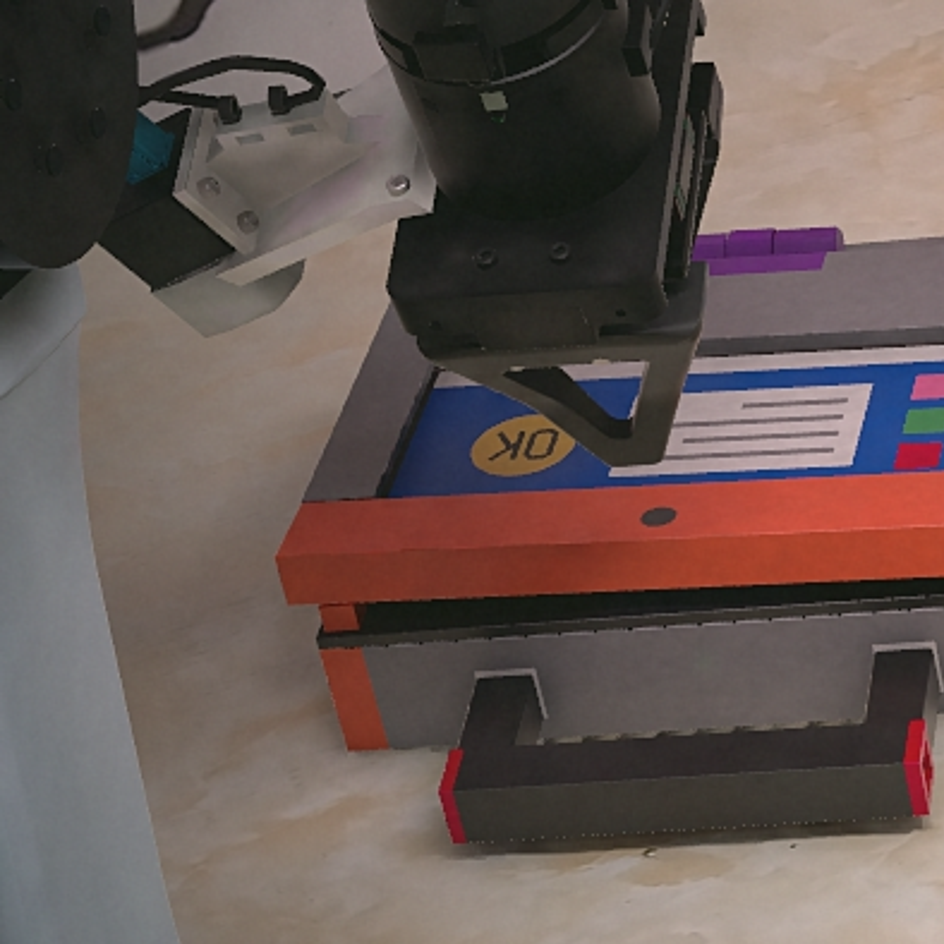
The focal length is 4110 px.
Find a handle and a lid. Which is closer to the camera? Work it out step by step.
Handle: at (775, 770), depth ≈ 106.0 cm
Lid: at (755, 303), depth ≈ 117.7 cm
Comparison: 106.0 < 117.7
Answer: handle
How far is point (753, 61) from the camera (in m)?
1.44
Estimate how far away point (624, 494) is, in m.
1.11
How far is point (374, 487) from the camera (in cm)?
112.8
